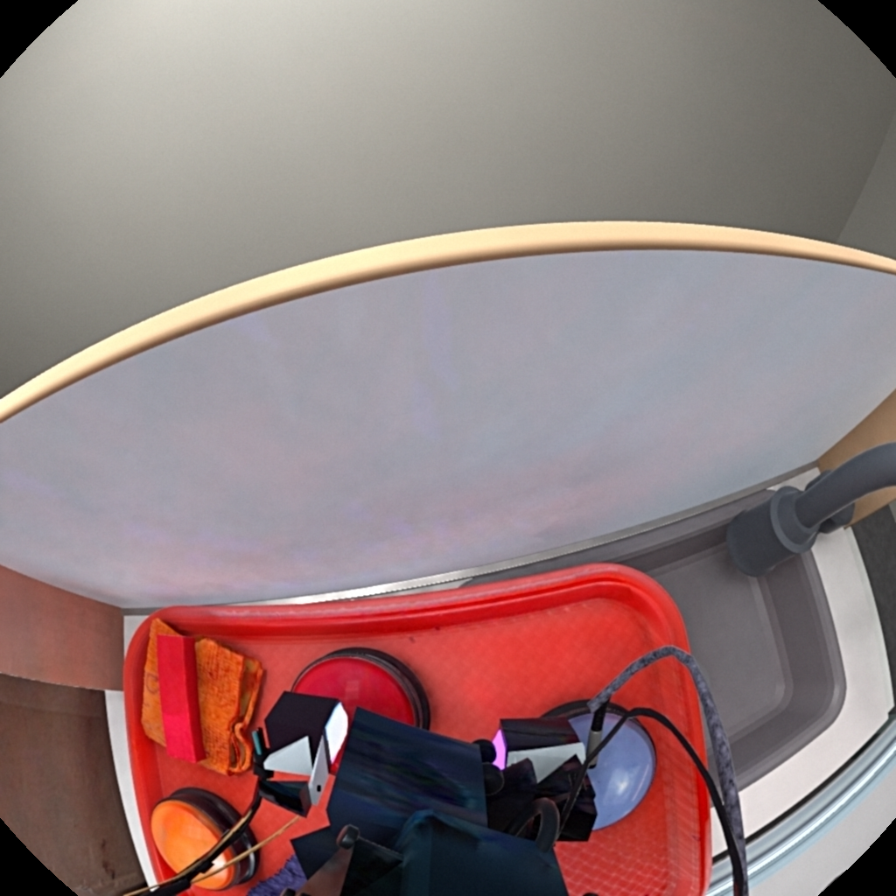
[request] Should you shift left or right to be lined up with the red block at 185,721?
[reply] Left, that's it.
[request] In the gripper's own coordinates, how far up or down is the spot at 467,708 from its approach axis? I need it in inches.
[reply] The TCP, moving up or down in the gripper's frame to center on the spot at 467,708, needs to go 0.9 inches down.
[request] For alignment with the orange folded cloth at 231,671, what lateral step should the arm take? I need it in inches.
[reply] Just about 4.8 inches left.
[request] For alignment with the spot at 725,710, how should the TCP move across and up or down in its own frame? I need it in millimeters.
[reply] Aligning the claw with the spot at 725,710 in the gripper's own frame takes 245 millimeters right and 89 millimeters down.
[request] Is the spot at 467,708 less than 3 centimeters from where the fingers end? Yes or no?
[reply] no
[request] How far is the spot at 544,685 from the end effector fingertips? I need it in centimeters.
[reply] The fingertips are 9.0 centimeters from the spot at 544,685.
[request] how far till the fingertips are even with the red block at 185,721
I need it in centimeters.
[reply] Approx. 3.2 centimeters.
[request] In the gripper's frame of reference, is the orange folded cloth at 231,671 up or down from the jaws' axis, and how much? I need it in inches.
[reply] The gripper's vertical error to the orange folded cloth at 231,671, expressed in its own frame, is 0.4 inches down.
